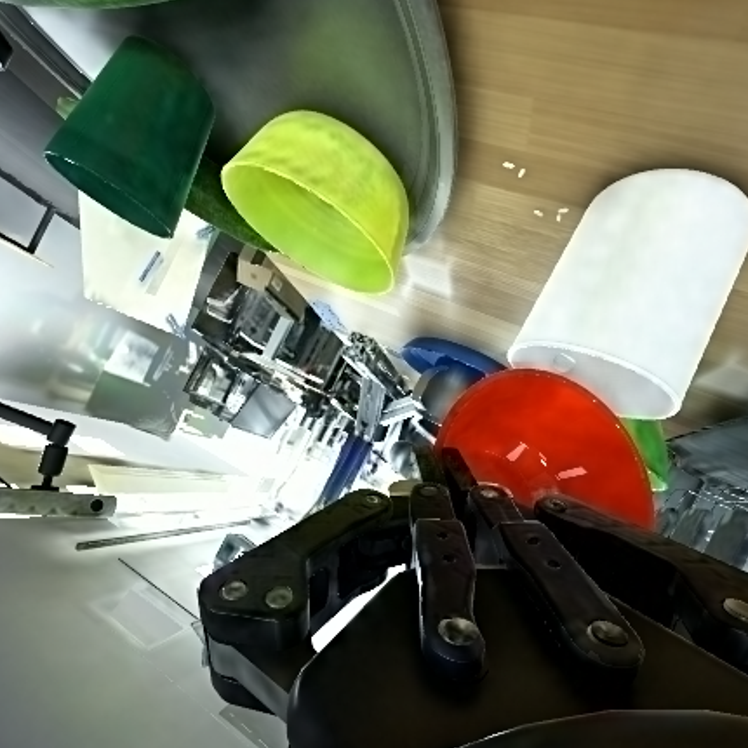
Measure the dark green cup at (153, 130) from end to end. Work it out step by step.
Physical span ≈ 10.4 cm
Opposite edges: (100, 203), (194, 75)
Span in the image = √((194 − 100)² + (203 − 75)²) = 159 px
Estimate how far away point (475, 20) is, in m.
0.146
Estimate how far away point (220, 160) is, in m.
0.330
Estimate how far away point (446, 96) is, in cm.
16.7
